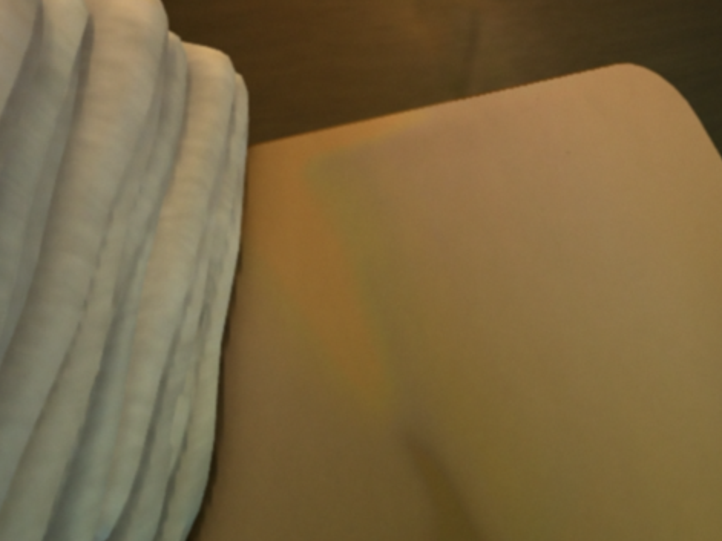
What's the spatial distance between the surface at (333,535) and the folded white towel @ (22,445)? Reply in plain English.
Estimated: 8.0 centimetres.
Do you think the surface at (97,124) or the surface at (620,155) is closer to the camera? Reply in plain English.
The surface at (97,124), I think.
So how far is the surface at (334,521) from the surface at (97,124)? Reply in plain English.
Roughly 11.3 centimetres.
Any idea how far the surface at (571,432) is from the surface at (620,155)? Reply in plain English.
Roughly 13.3 centimetres in a straight line.
Determine the additional camera distance of the surface at (334,521) over the folded white towel @ (22,445). Reply in plain English.
4.8 centimetres, approximately.
Give the depth of the surface at (333,535) relative to the camera. Reply in plain English.
The surface at (333,535) sits about 13.1 centimetres away.
